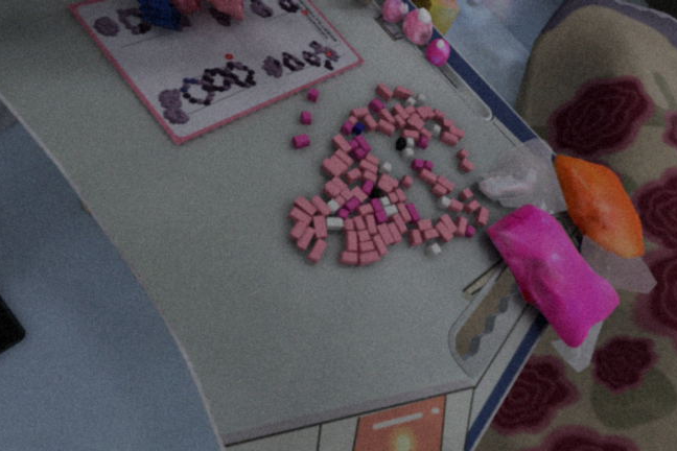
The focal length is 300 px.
### What would the pink bag @ 523,252 measure tip to tip?
[a] 7.2 cm [b] 20.9 cm [c] 4.3 cm [d] 12.3 cm
[d]

### Estimate how far from the lens the pink bag @ 523,252 is.
[a] 51.5 cm [b] 24.9 cm
[b]

